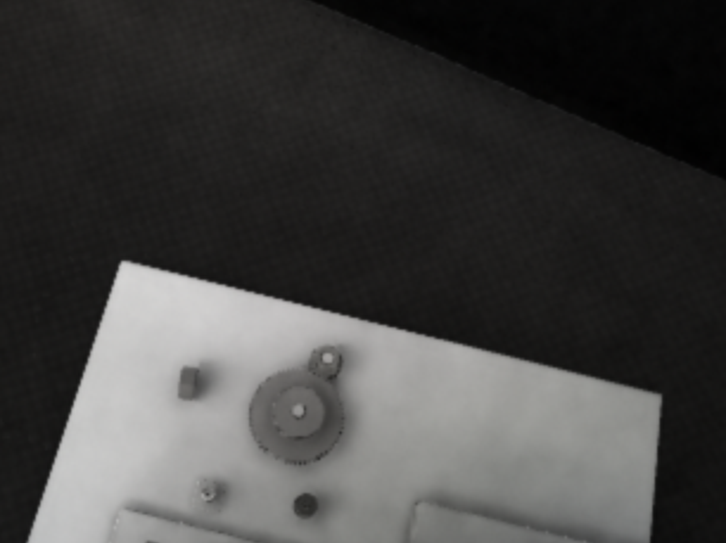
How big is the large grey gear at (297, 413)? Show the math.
Real size ≈ 6.2 cm
Edges: (275, 459), (317, 374)
Size in the image = √((317 - 275)² + (459 - 374)²) = 95 px
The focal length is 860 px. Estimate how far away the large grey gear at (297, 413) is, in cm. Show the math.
Depth = focal length · real size / size in the image = 860 · 6.2 / 95 = 56.1 cm
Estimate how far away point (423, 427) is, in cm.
56.8
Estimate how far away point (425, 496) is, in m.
0.552
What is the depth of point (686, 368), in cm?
60.3
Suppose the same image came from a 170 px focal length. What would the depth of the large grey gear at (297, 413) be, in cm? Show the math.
Depth = focal length · real size / size in the image = 170 · 6.2 / 95 = 11.1 cm
